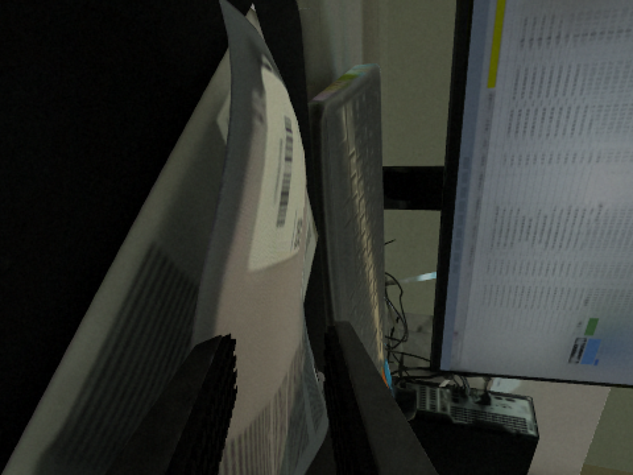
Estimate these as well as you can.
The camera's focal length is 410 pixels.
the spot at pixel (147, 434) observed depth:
64 mm
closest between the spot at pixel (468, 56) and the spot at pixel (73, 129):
the spot at pixel (73, 129)
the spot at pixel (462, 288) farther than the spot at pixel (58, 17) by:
521 mm
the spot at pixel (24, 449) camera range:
74 mm
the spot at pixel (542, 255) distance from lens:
556 mm
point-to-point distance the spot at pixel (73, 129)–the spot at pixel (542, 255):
586 mm
